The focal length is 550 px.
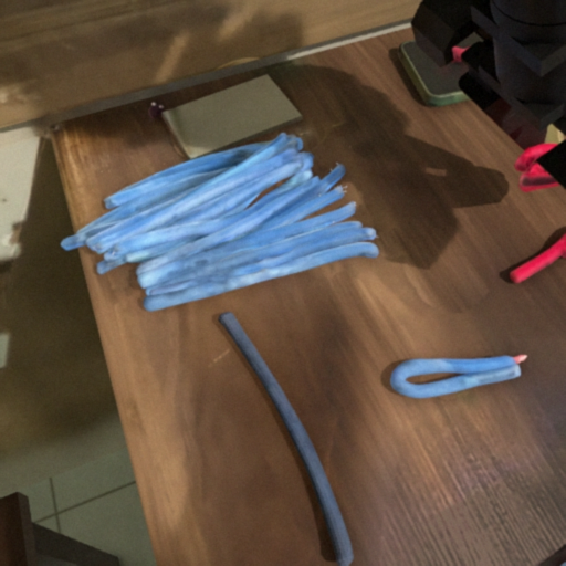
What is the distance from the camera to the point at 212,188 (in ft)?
1.21

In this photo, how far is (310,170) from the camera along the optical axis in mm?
399

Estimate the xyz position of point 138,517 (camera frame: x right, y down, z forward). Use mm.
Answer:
(-260, 423, 983)

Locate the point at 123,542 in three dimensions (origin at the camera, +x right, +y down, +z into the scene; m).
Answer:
(-0.282, 0.457, 0.962)

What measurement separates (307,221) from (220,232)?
2.36 inches

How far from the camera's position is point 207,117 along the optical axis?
0.44 meters

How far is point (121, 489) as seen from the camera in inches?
39.76

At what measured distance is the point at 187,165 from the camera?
404mm

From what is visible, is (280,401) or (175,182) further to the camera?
(175,182)

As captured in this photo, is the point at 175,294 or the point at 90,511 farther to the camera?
the point at 90,511

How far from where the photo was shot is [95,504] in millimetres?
996

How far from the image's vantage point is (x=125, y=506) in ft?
3.26

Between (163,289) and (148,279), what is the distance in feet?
0.04

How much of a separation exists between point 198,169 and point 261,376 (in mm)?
168

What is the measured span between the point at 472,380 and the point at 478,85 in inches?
6.78

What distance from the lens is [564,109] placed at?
0.865ft
